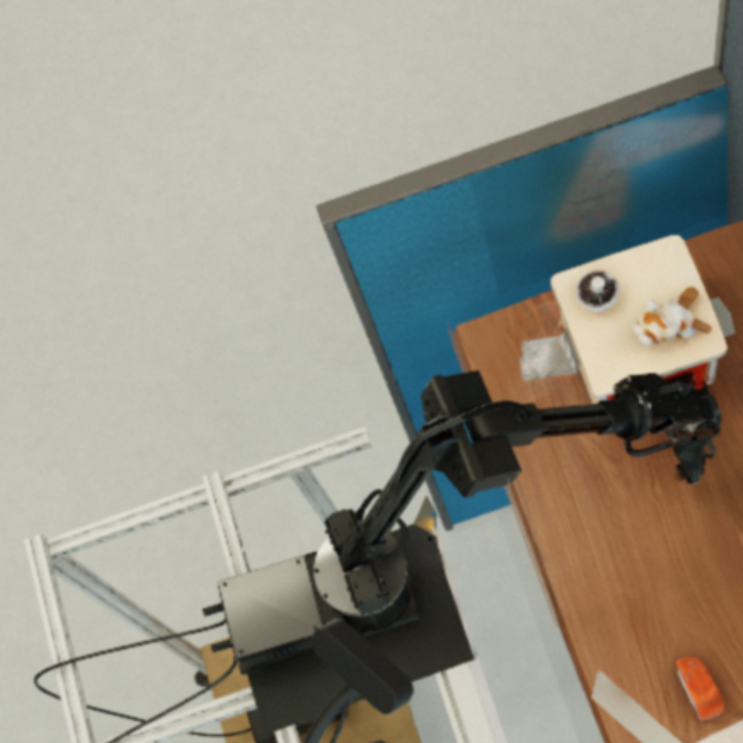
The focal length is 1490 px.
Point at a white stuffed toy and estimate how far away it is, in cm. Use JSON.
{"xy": [665, 322], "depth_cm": 155.4}
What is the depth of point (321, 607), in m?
1.53
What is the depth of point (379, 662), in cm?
120.9
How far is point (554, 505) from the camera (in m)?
1.64
